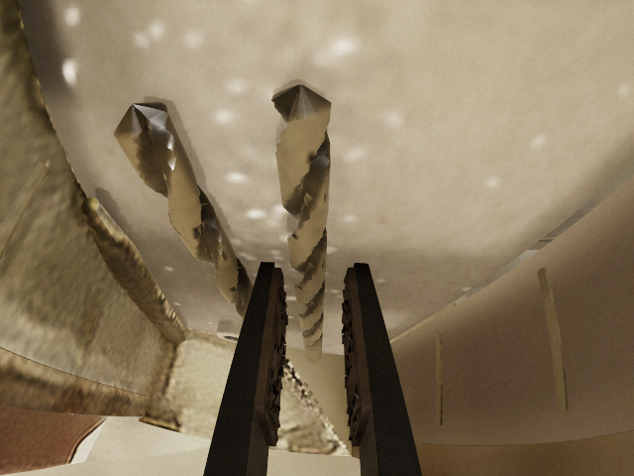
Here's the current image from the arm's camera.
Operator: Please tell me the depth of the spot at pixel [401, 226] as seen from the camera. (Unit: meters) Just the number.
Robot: 0.077
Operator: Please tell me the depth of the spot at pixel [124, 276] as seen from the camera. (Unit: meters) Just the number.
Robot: 0.091
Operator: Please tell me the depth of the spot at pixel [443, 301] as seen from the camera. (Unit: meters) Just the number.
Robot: 0.114
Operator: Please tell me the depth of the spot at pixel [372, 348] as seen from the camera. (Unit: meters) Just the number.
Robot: 0.069
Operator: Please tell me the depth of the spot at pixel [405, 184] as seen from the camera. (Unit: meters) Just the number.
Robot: 0.065
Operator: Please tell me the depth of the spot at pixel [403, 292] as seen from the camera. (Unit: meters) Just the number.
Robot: 0.109
